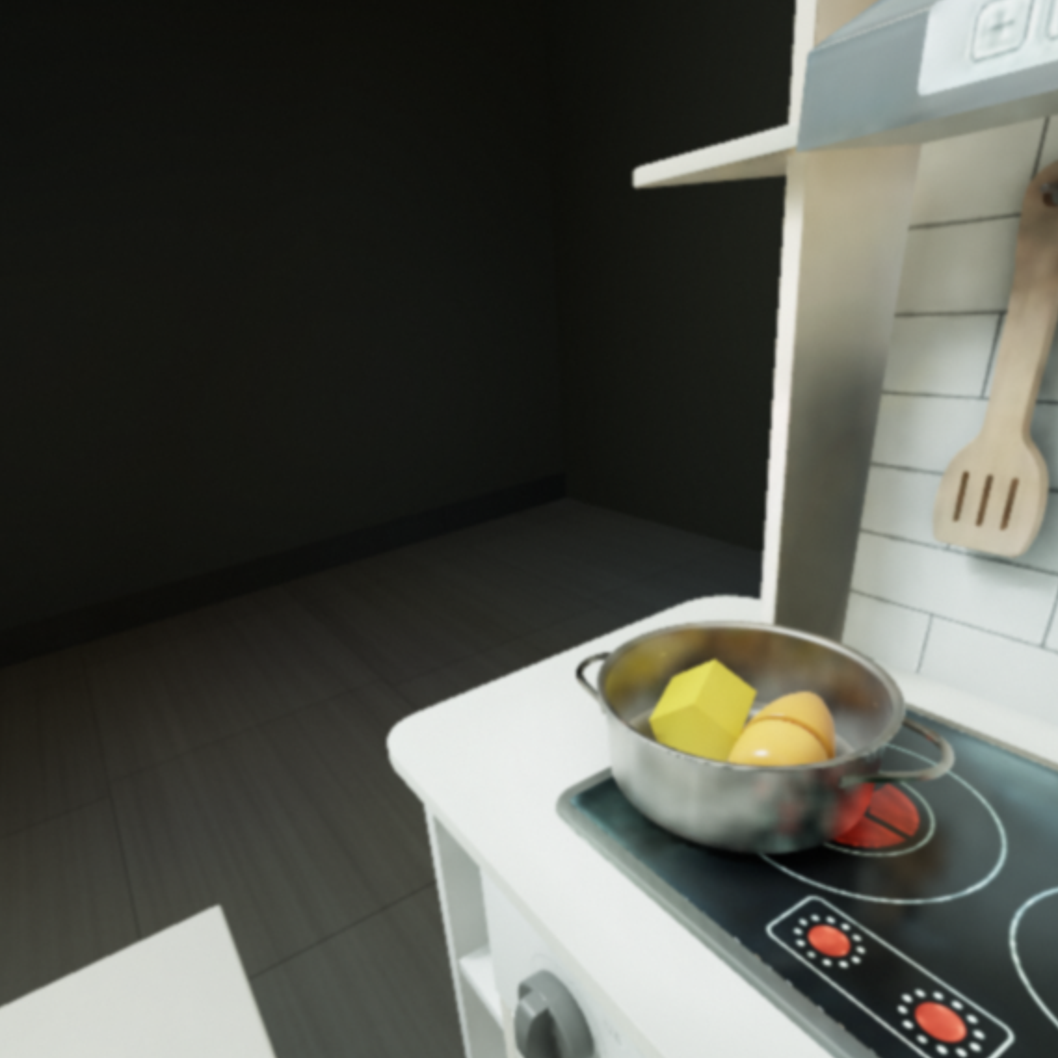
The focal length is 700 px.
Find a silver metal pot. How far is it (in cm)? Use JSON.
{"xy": [832, 809], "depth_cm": 26.9}
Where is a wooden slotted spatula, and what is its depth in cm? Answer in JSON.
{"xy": [986, 515], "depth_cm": 31.8}
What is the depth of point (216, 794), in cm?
128.2
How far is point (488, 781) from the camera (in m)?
0.355
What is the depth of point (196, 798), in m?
1.280
